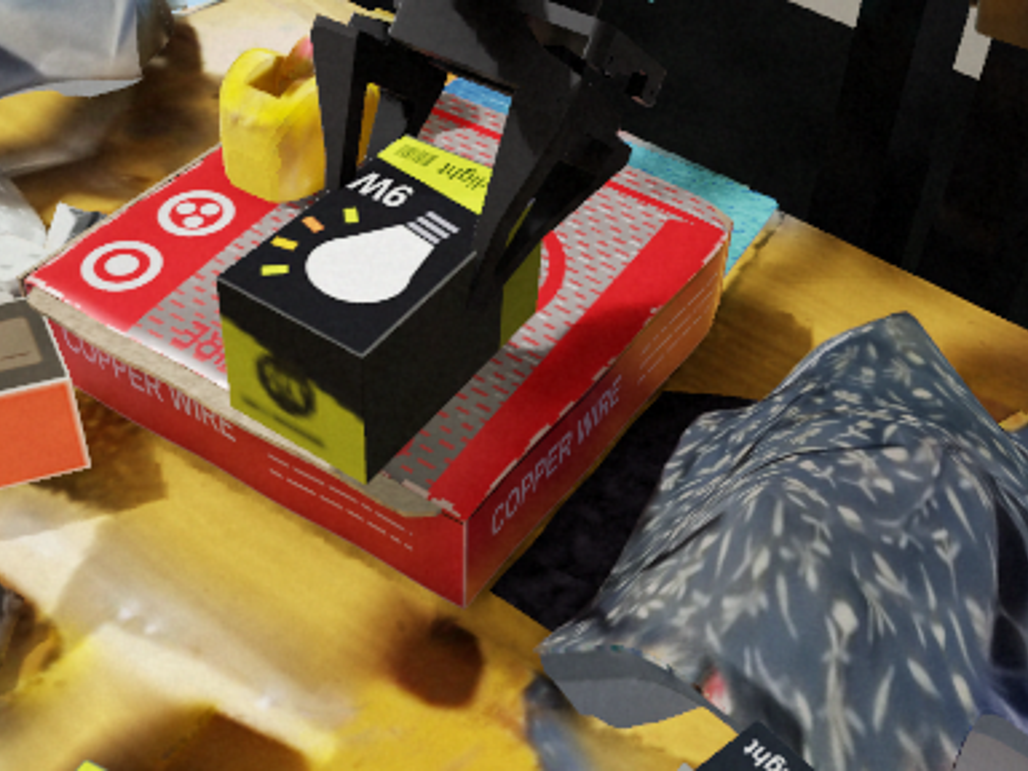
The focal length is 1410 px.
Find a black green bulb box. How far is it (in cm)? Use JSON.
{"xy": [373, 325], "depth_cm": 43.1}
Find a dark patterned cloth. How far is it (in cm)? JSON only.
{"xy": [863, 534], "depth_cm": 47.7}
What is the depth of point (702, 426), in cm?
57.9
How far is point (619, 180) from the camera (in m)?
0.65
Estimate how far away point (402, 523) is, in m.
0.52
